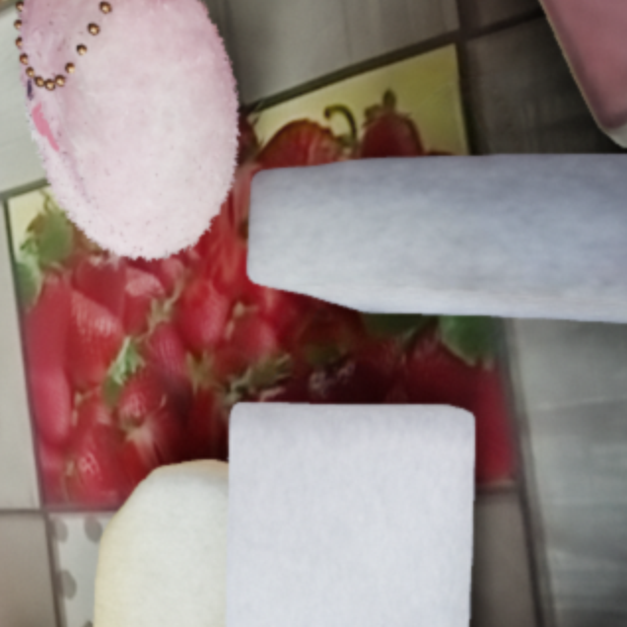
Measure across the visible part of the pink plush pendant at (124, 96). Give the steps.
Actual size ≈ 4.6 cm
Opposite edges: (30, 126), (229, 65)
Size in the image = √((229 − 30)² + (126 − 65)²) = 208 px
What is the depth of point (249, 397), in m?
0.18
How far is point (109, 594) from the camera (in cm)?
17.0
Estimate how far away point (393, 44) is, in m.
0.15
